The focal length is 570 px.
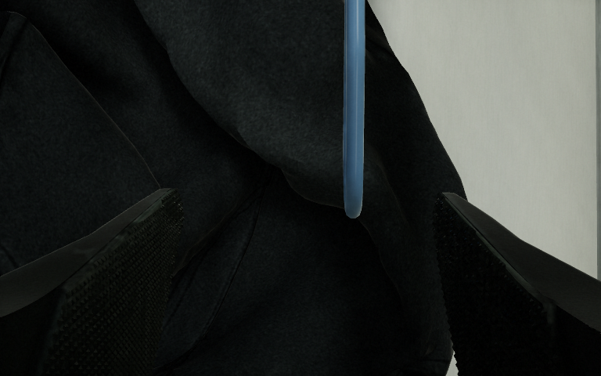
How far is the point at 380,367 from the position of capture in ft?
1.026

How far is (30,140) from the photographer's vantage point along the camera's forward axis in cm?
26.3

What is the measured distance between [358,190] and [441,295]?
20.5cm

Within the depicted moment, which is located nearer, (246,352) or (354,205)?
(354,205)

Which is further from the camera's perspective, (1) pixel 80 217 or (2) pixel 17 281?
(1) pixel 80 217

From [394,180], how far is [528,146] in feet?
0.600

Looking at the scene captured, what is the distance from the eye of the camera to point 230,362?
1.023 feet

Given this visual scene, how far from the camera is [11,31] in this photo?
260 millimetres

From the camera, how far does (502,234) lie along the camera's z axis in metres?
0.109

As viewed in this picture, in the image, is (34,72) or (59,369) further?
(34,72)

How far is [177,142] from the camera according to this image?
13.29 inches

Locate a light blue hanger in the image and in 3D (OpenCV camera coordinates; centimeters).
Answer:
(354, 144), at (1.2, -1.0, 12.7)

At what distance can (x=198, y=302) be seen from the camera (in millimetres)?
333

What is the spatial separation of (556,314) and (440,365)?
0.813ft

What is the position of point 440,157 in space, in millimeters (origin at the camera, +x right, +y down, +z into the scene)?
(81, -17, 332)

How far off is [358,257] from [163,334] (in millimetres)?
122

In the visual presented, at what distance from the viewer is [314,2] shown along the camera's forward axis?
0.973 feet

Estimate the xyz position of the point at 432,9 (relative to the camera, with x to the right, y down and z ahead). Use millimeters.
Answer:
(97, -131, 421)
